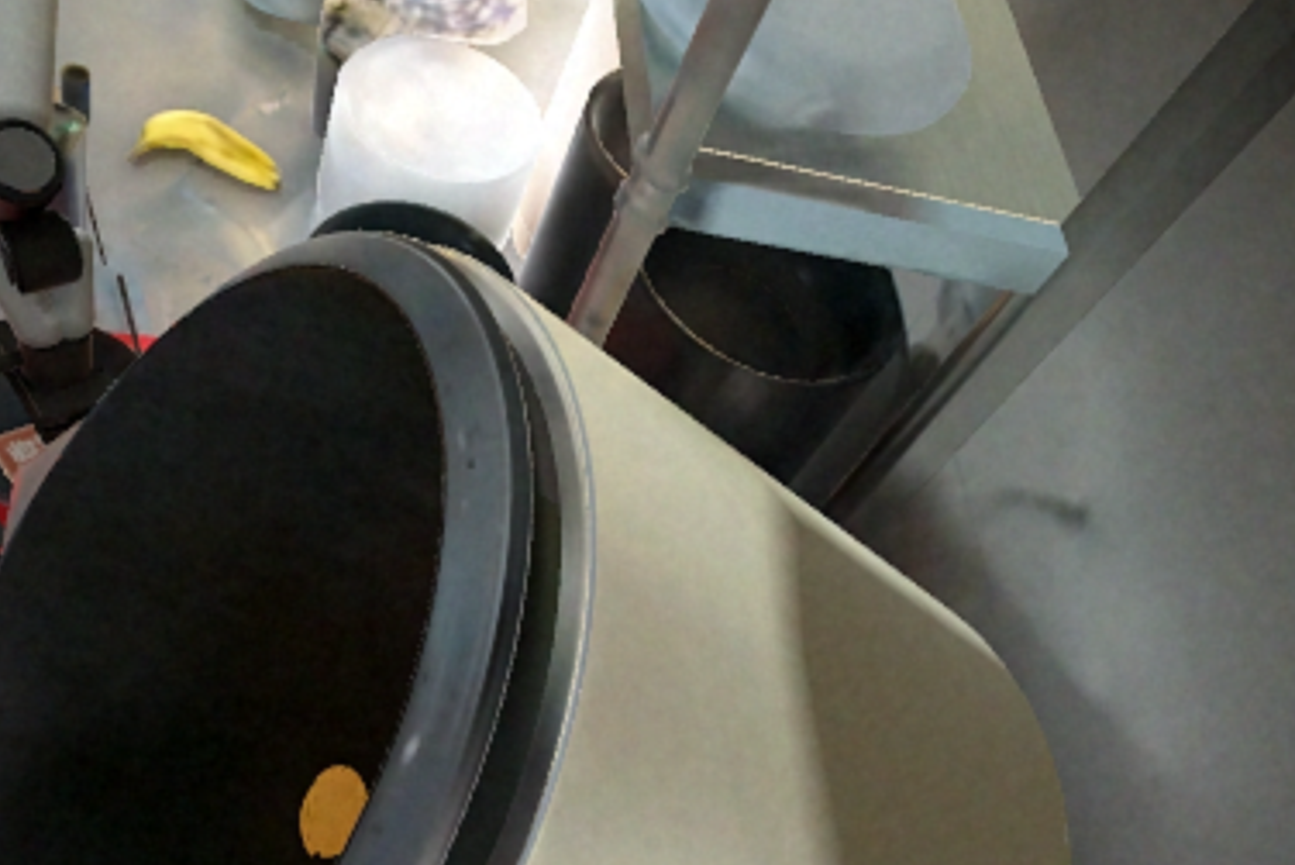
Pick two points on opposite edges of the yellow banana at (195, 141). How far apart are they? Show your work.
True span ≈ 13.3 cm
Endpoints: (139, 130), (267, 156)
Span in pixels = √((267 - 139)² + (156 - 130)²) = 131 px
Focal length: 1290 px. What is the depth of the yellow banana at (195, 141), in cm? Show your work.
Depth = focal length · true span / span in pixels = 1290 · 13.3 / 131 = 131.0 cm
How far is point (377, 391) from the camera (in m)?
0.686
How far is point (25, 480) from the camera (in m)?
0.750
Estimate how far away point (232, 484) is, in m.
0.720
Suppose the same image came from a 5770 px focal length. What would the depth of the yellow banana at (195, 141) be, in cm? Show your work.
Depth = focal length · true span / span in pixels = 5770 · 13.3 / 131 = 585.8 cm
